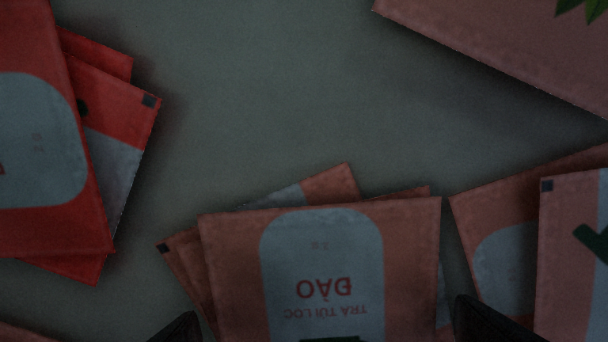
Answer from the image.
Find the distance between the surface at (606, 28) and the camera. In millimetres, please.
71 millimetres
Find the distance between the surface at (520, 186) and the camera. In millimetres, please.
93 millimetres
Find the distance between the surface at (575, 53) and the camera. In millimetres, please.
74 millimetres
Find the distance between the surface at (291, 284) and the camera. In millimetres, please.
89 millimetres
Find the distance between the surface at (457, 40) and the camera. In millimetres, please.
74 millimetres
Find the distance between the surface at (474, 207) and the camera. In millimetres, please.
95 millimetres
